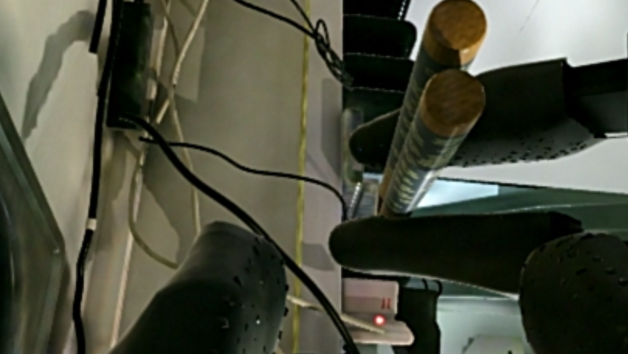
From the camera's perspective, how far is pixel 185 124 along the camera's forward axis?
795 mm

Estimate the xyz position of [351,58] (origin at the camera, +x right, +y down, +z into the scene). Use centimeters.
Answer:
(4.7, -14.8, 87.5)

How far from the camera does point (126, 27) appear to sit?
748 mm

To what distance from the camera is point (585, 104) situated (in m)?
0.144

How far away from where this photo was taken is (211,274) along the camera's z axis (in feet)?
0.253

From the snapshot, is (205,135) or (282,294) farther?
(205,135)

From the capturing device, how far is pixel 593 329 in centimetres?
7.2

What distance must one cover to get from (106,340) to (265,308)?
23.53 inches

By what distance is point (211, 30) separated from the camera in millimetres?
870

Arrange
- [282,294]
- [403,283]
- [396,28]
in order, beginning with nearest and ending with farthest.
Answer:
[282,294] < [403,283] < [396,28]

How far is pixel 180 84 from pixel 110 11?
0.421 feet

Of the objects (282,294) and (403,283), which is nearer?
(282,294)

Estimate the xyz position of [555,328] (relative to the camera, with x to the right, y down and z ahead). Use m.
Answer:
(0.030, 0.019, 0.084)

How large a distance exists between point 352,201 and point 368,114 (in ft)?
0.433

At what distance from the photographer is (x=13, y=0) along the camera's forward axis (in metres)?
0.435

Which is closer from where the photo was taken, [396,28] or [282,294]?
[282,294]

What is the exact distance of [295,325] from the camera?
0.667m

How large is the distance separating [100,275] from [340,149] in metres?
0.283

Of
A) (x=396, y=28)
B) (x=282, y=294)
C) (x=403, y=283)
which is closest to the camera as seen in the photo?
(x=282, y=294)

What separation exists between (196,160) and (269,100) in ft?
0.393

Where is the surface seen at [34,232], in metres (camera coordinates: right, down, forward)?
(-0.208, 0.041, 0.519)

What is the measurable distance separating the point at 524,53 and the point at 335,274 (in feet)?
2.847

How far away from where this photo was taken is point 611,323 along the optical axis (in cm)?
6.8
